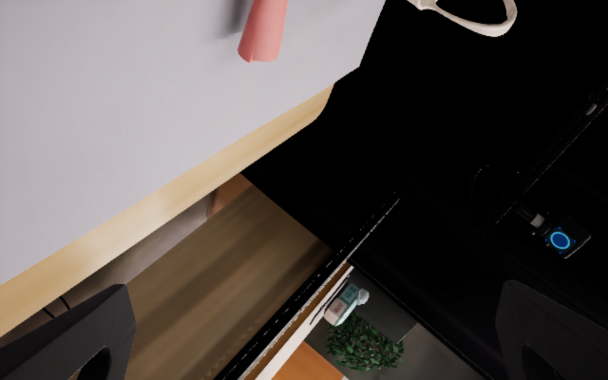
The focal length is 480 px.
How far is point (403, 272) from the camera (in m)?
1.50
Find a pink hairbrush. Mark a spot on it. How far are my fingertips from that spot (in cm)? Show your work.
Where the fingertips would meet: pixel (313, 302), depth ~ 11.8 cm
Pink hairbrush: pixel (265, 26), depth ~ 33.0 cm
Forward = object depth - fingertip depth = 33.0 - 11.8 = 21.2 cm
Right of the fingertips ~ -2.9 cm
Down from the fingertips ~ -13.9 cm
Straight-line distance = sqrt(forward**2 + right**2 + down**2) = sqrt(21.2**2 + (-2.9)**2 + (-13.9)**2) = 25.5 cm
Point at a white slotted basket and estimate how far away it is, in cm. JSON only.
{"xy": [510, 4], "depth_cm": 39.2}
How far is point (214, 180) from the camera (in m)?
0.56
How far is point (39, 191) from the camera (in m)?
0.30
